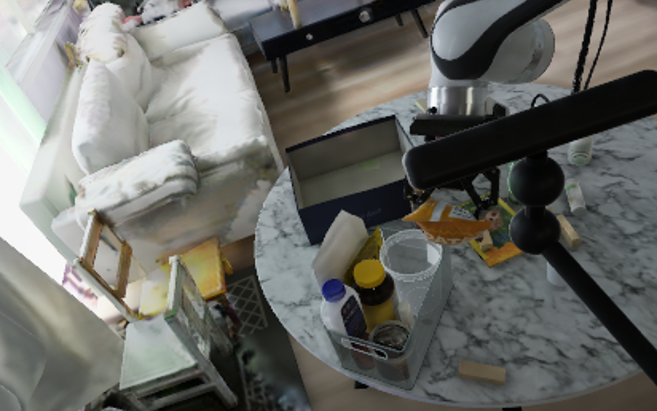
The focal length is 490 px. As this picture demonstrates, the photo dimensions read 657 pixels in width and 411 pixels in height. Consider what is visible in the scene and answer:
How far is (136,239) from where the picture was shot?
6.907 feet

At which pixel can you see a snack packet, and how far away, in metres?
[448,225], 0.727 metres

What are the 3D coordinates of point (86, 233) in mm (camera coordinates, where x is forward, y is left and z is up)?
(1705, 828, -95)

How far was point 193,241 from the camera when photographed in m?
2.219

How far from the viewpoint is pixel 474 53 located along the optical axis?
0.578 meters

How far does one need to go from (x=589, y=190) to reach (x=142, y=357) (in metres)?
1.431

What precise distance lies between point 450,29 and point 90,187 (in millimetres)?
1688

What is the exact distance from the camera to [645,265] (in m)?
0.916

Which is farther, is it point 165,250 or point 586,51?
point 165,250

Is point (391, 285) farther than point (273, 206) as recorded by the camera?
No

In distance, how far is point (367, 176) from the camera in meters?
1.321

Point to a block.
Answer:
(474,373)

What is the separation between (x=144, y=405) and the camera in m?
1.633

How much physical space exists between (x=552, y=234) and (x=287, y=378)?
1564 mm

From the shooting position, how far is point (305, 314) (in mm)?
1028

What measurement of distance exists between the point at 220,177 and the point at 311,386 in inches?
34.90

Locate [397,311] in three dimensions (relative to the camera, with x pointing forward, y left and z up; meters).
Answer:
(0.893, -0.125, -0.191)

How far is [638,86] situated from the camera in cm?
31.2

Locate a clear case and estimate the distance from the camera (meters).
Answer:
[424,328], 0.859 meters

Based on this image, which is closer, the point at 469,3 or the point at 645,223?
the point at 469,3
